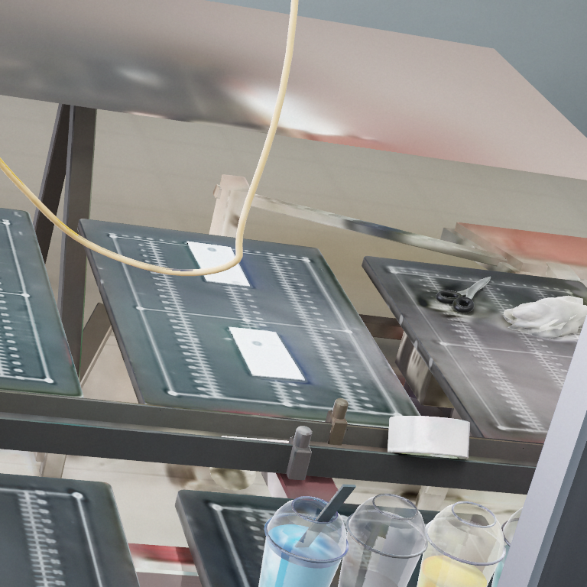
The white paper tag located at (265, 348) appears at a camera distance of 2.6 meters.
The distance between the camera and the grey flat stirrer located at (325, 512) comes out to 1.9 meters.
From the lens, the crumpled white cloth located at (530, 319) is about 2.9 meters away.
